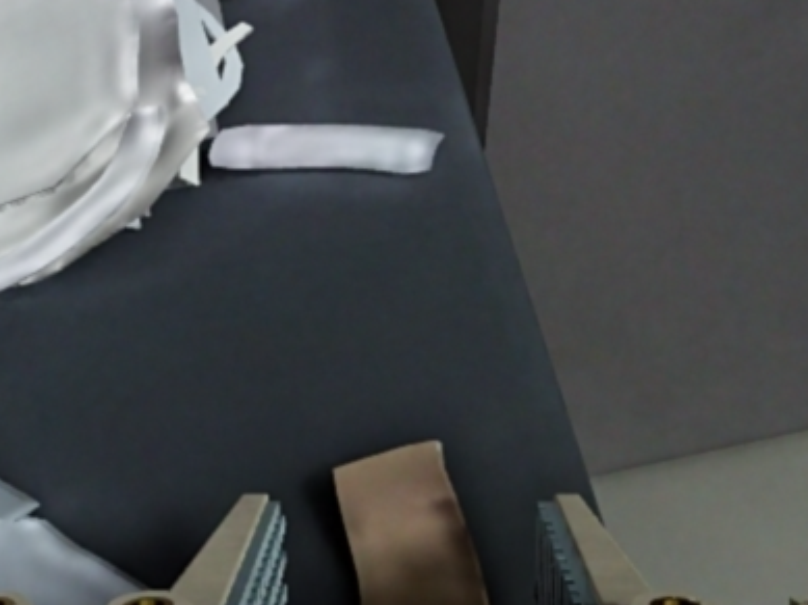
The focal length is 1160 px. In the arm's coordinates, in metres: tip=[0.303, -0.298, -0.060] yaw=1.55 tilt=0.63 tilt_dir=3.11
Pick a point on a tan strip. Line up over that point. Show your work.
Tan strip: at (399, 502)
Going straight down, the gripper lands at: (410, 579)
Offset right in the picture ≈ -0.002 m
Offset up in the picture ≈ 0.013 m
Picture right, in the arm's axes = (cos(yaw), sin(yaw)) = (cos(1.55), sin(1.55)) = (0.021, 1.000)
Picture up, in the arm's axes = (-sin(yaw), cos(yaw)) = (-1.000, 0.021)
Move = offset right * picture right + offset up * picture up = -0.002 * (0.021, 1.000) + 0.013 * (-1.000, 0.021) = (-0.013, -0.002) m
New position = tip + move = (0.303, -0.298) + (-0.013, -0.002) = (0.290, -0.300) m
Length of the move = sqrt((-0.013)^2 + (-0.002)^2) = 0.013 m
Lined up to begin with (within 0.02 m)? 0.013 < 0.02, so yes
